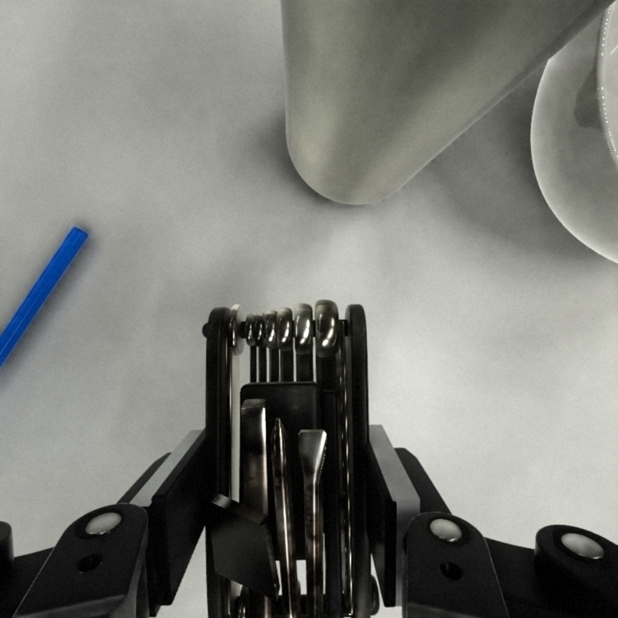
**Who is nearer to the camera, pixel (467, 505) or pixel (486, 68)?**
pixel (486, 68)

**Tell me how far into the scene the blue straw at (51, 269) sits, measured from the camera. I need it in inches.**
about 7.0 inches

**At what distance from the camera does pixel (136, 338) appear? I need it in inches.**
about 7.5 inches

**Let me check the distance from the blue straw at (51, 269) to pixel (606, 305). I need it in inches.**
about 11.9 inches

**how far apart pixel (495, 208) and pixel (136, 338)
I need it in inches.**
about 8.2 inches

